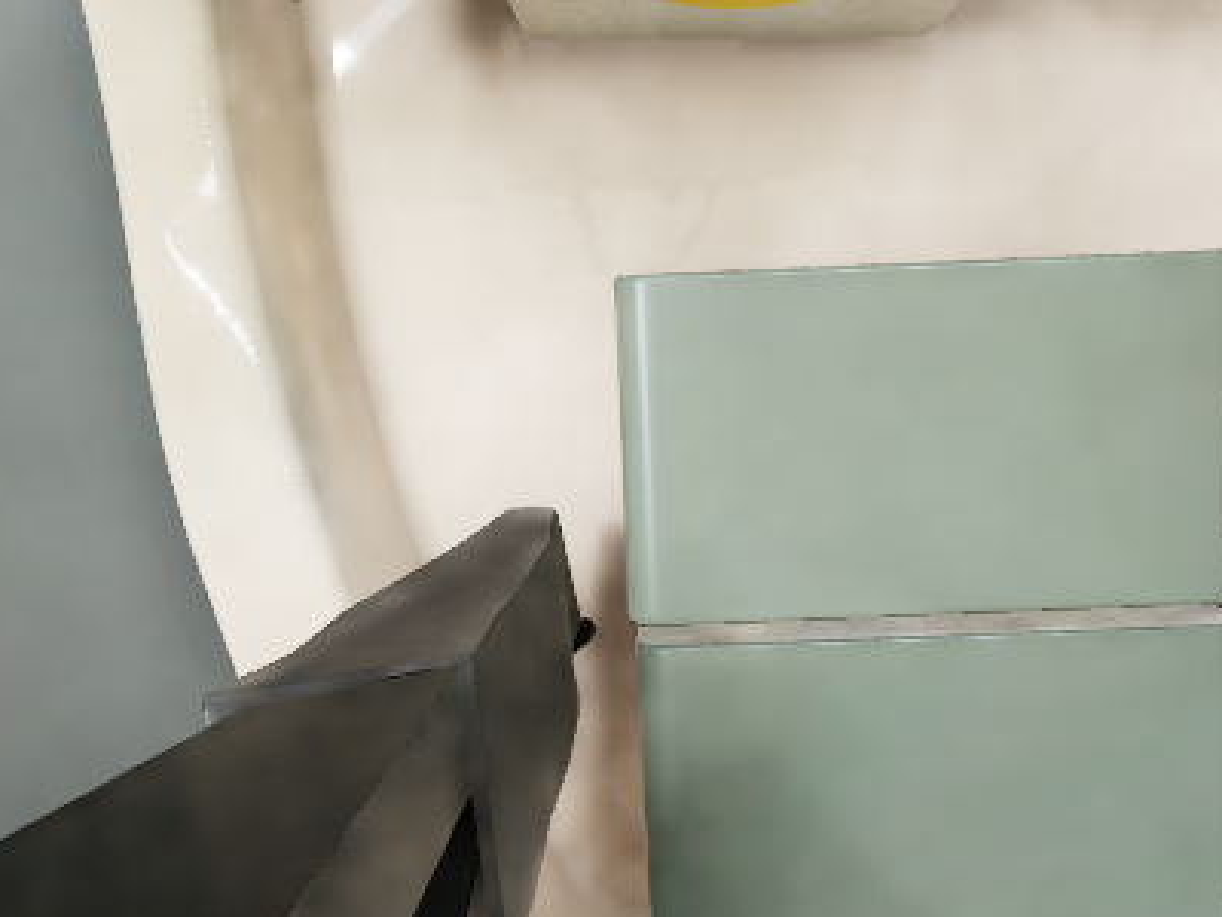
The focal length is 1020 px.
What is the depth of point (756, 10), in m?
0.086
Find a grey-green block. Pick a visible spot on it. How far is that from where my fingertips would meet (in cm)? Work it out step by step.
Where the fingertips would meet: at (867, 573), depth ≈ 8.9 cm
Grey-green block: at (1012, 374), depth ≈ 6.0 cm
Forward = object depth − fingertip depth = 6.0 − 8.9 = -2.9 cm
Right of the fingertips ≈ 0.2 cm
Down from the fingertips ≈ -1.6 cm
Straight-line distance = √(forward² + right² + down²) = √((-2.9)² + 0.2² + (-1.6)²) = 3.3 cm
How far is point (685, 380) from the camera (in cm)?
6.0
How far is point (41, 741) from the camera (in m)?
0.105
